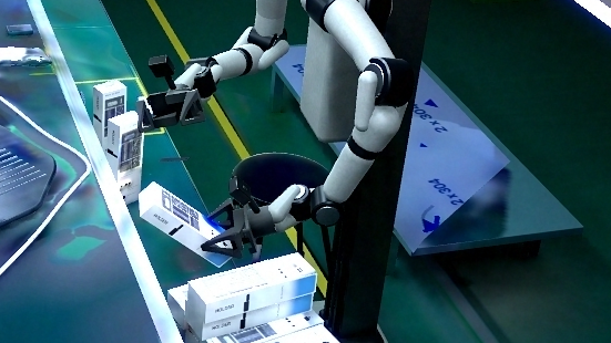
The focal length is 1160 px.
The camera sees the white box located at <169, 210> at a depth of 2.15 meters.
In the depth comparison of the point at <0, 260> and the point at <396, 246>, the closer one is the point at <0, 260>.
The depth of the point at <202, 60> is 2.48 meters.
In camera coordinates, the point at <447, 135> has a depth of 4.03 meters.
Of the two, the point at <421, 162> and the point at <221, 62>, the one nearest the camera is the point at <221, 62>.
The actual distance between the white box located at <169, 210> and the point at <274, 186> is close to 1.08 meters.
